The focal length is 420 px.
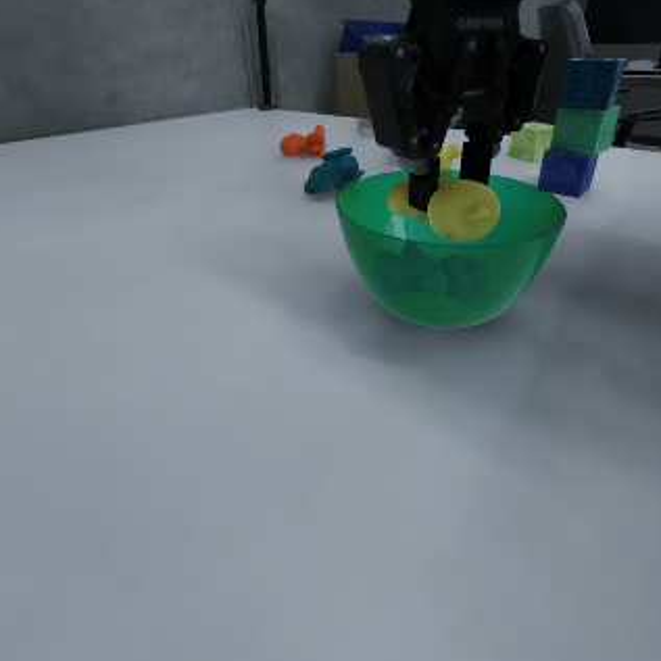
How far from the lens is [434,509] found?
0.637 ft

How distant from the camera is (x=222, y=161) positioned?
69.1 centimetres

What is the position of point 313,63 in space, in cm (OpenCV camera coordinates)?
(-6.5, -105.8, 147.8)

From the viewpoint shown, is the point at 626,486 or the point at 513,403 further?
the point at 513,403

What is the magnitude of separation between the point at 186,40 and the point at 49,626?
4.116 feet

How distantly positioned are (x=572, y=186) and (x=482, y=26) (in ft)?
1.174

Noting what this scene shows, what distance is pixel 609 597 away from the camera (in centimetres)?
16.5

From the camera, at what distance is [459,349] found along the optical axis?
0.903ft

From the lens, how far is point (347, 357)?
0.274 m

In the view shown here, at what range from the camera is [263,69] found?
44.18 inches

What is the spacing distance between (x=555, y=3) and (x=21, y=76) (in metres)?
1.791

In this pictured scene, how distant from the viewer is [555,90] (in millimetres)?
1611

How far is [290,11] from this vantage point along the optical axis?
51.56 inches

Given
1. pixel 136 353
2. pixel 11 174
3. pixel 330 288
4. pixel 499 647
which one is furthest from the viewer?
pixel 11 174

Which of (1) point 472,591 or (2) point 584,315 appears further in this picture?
(2) point 584,315

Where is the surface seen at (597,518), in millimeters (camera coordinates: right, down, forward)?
(113, 76, 187)

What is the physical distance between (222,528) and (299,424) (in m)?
0.059
